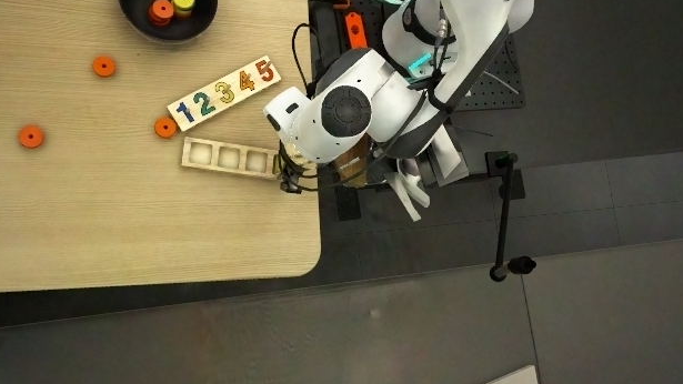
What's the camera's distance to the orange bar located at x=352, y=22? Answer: 1.370 metres
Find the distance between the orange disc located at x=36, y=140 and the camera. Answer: 1.018 metres
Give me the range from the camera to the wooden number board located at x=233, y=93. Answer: 1.140 metres
